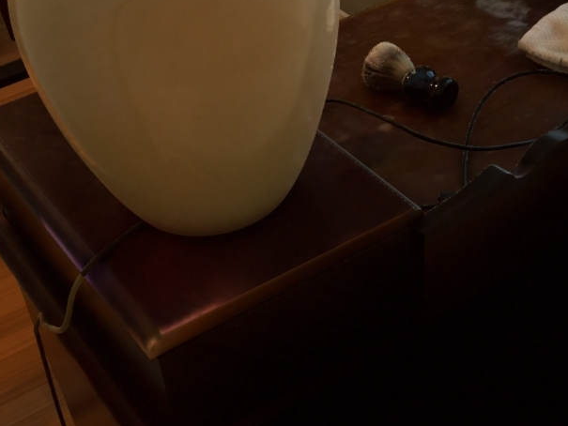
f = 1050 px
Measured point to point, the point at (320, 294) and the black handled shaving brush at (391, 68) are forty-one centimetres apart.
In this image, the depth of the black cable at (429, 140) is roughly one hundred centimetres.
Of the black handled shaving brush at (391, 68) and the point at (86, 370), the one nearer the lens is the point at (86, 370).
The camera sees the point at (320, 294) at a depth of eighty centimetres.
